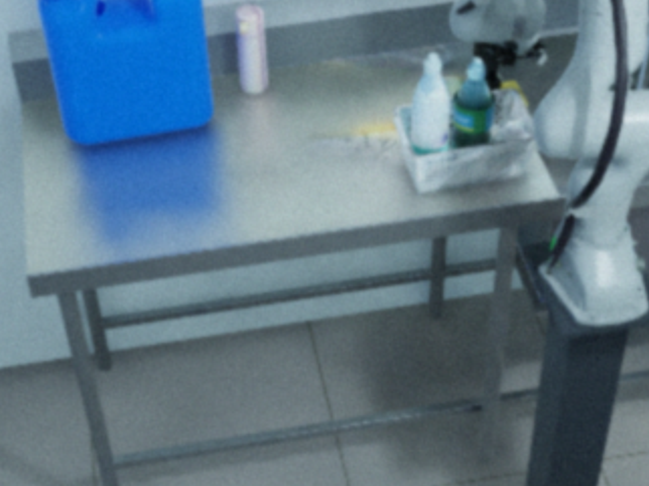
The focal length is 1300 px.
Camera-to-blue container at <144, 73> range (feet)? 8.7 feet
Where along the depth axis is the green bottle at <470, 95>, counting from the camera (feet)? 8.2 feet
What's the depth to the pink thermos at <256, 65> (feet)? 9.3 feet
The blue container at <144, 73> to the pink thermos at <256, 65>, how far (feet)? 0.9 feet
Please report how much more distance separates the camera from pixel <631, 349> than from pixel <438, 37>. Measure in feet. 1.7 feet
